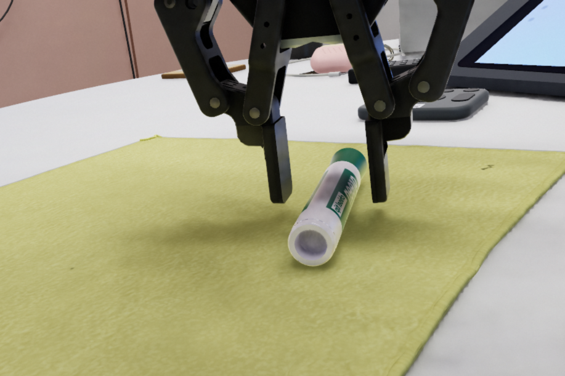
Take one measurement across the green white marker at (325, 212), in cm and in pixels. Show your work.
Physical span: about 1.8 cm
Endpoints: (306, 203), (345, 223)
Apparent span = sqrt((345 - 306)^2 + (223 - 203)^2) = 44 px
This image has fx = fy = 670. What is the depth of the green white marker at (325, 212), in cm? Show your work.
Depth = focal length * physical span / apparent span = 670 * 1.8 / 44 = 27.4 cm
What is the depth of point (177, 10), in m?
0.290
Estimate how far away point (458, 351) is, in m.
0.196
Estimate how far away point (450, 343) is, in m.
0.200
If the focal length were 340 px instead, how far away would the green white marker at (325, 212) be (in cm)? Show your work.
Depth = focal length * physical span / apparent span = 340 * 1.8 / 44 = 13.9 cm
